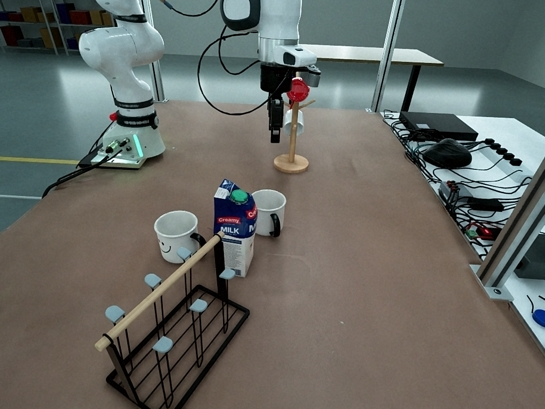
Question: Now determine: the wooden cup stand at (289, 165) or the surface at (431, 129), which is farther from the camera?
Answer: surface at (431, 129)

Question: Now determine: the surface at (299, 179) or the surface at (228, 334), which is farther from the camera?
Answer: surface at (299, 179)

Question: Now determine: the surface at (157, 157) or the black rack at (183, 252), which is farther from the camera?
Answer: surface at (157, 157)

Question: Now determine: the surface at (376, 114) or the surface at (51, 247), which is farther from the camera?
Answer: surface at (376, 114)

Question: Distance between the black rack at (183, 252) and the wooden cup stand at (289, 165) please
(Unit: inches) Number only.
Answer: 25.4

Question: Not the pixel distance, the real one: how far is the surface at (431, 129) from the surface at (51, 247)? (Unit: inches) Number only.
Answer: 55.6

